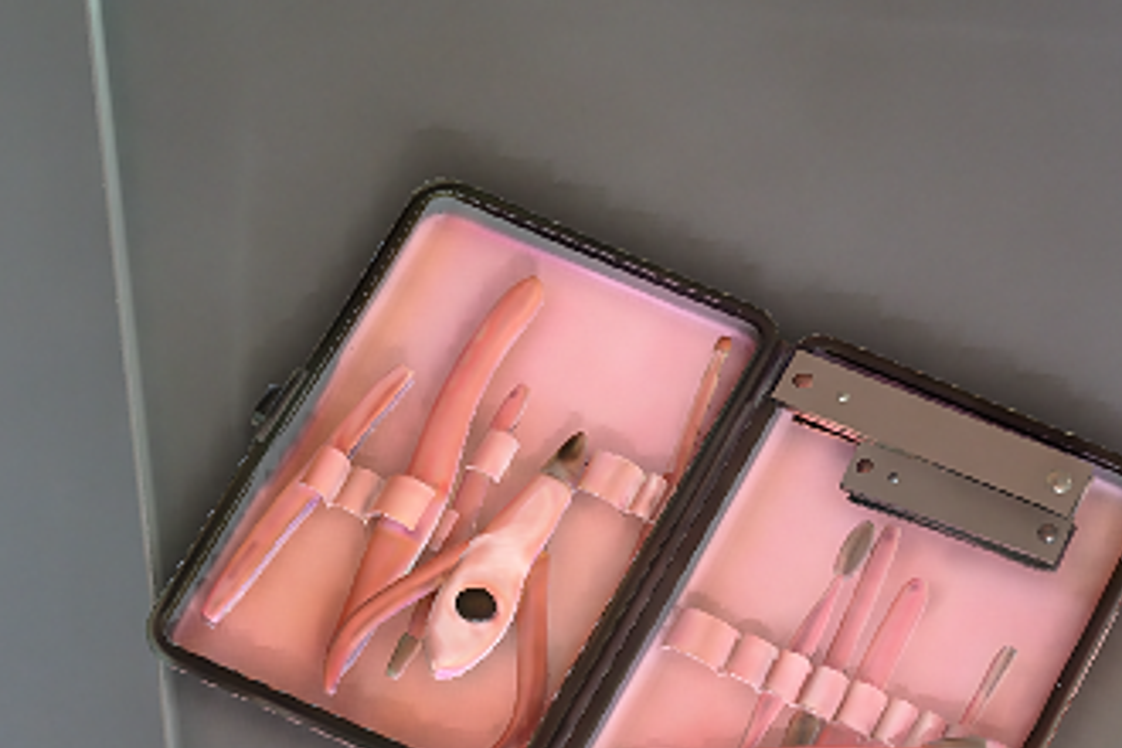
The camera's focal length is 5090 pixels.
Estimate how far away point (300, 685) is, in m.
1.208
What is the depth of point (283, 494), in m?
1.229
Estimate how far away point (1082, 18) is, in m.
1.318
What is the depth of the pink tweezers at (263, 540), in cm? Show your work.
Actual size ≈ 4.4 cm
Opposite edges: (200, 619), (308, 486)
Size in pixels = √((308 − 200)² + (619 − 486)²) = 171 px
Distance from the camera = focal length × actual size ÷ size in pixels = 5090 × 4.4 ÷ 171 = 131.0 cm
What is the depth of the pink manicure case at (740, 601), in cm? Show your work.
Actual size ≈ 20.9 cm
Opposite edges: (265, 392), (1049, 738)
Size in pixels = √((1049 − 265)² + (738 − 392)²) = 857 px
Distance from the camera = focal length × actual size ÷ size in pixels = 5090 × 20.9 ÷ 857 = 124.1 cm
